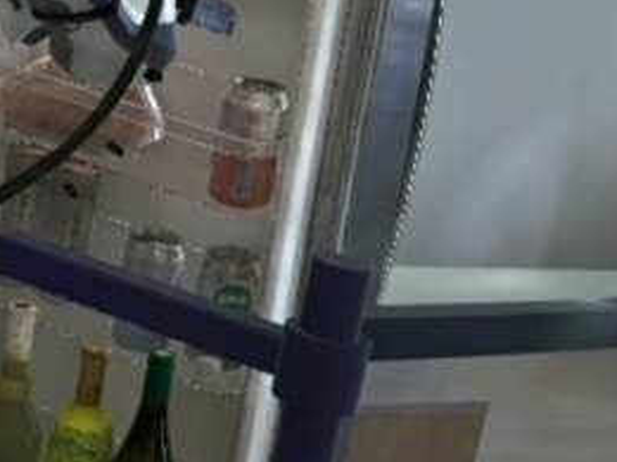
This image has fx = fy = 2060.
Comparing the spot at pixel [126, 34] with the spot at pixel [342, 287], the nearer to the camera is the spot at pixel [342, 287].
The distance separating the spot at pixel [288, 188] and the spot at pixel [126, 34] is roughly 0.49 m.
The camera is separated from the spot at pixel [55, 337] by 2.30 m.
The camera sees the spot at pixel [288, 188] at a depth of 2.00 m.
